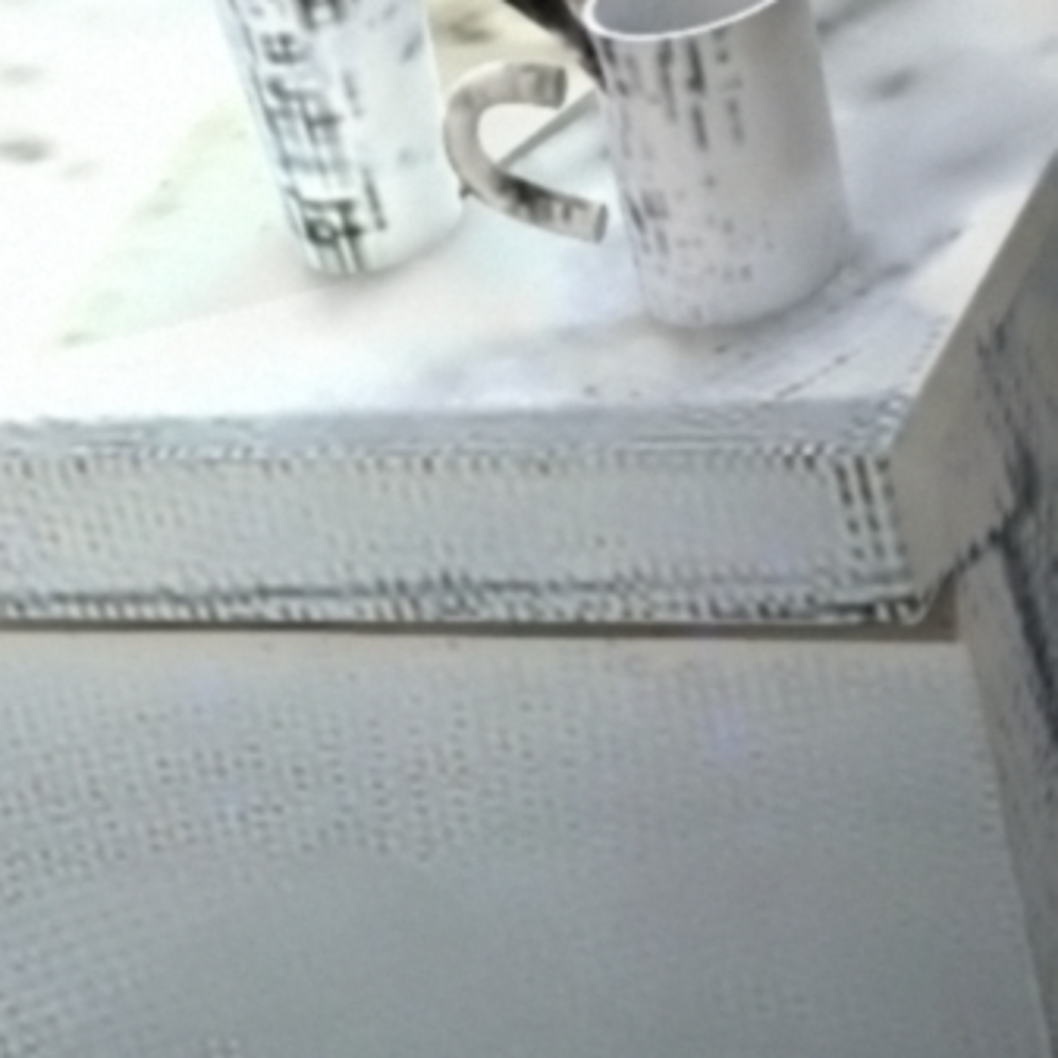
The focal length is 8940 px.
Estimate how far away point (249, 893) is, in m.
2.363
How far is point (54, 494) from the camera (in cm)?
229.4
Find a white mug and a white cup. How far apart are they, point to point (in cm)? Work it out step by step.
White mug: at (714, 105), depth ≈ 221.6 cm
White cup: at (321, 120), depth ≈ 230.3 cm
Offset across the image ≈ 9.3 cm
Depth offset = 230.3 - 221.6 = 8.7 cm
Distance = √(offset across the image² + depth offset²) = √(9.3² + 8.7²) = 12.7 cm
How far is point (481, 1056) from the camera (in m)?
2.361
